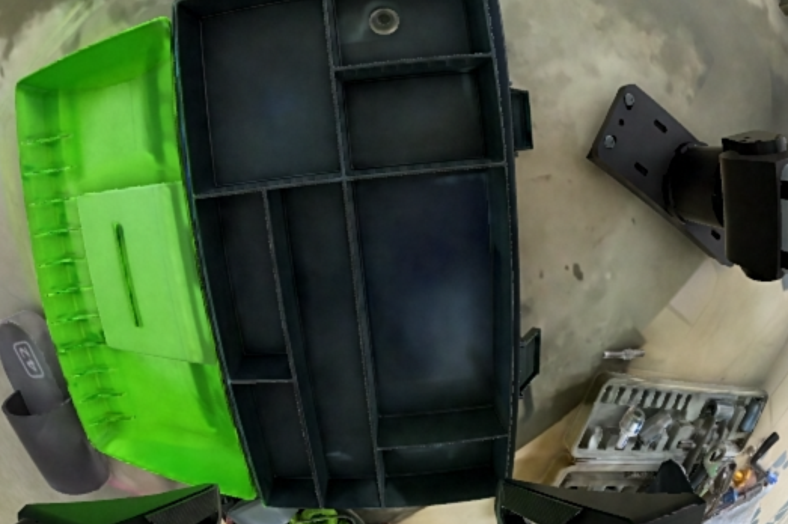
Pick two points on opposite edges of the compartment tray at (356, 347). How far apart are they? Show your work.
True size ≈ 19.1 cm
Edges: (200, 256), (510, 222)
Size in pixels = √((510 − 200)² + (256 − 222)²) = 312 px
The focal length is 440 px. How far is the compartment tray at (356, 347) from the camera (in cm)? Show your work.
Depth = focal length × true size / size in pixels = 440 × 19.1 / 312 = 26.9 cm
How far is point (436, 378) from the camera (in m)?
0.286
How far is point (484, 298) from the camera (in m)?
0.276
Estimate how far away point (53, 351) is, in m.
0.369
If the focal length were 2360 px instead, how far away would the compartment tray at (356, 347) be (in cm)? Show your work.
Depth = focal length × true size / size in pixels = 2360 × 19.1 / 312 = 144.5 cm
